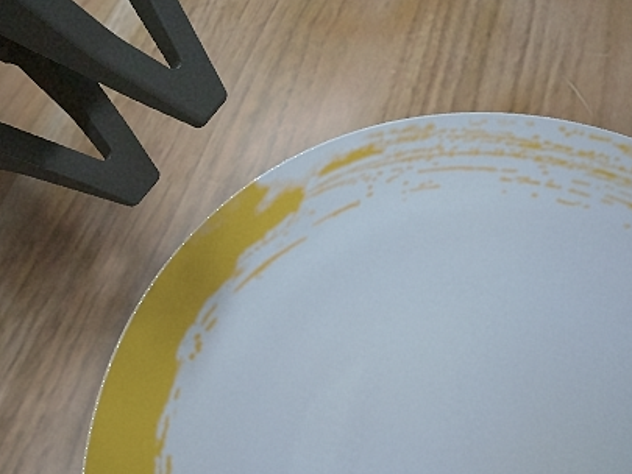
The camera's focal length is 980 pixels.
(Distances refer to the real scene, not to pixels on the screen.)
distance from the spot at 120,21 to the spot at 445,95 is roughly 13 cm
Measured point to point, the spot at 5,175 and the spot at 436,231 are 15 cm apart.
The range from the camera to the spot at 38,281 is 32 cm.
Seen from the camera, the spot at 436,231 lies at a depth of 33 cm.
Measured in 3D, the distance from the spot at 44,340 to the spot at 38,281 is 2 cm.
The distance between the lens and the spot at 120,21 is 37 cm.
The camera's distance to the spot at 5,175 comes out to 33 cm.
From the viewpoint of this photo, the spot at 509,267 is 33 cm away.
